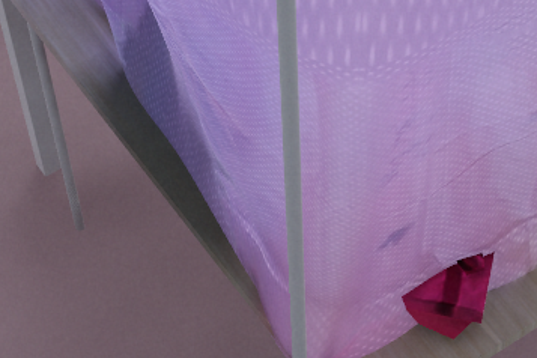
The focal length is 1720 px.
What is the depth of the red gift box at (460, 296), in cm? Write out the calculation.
True size ≈ 9.0 cm
Edge pixels: (443, 270), (477, 323)
Size in the image = √((477 - 443)² + (323 - 270)²) = 63 px
Distance from the camera = focal length × true size / size in the image = 1720 × 9.0 / 63 = 245.7 cm
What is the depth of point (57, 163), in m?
3.59
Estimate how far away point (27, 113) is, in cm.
343.3
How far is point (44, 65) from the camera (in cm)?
307.2
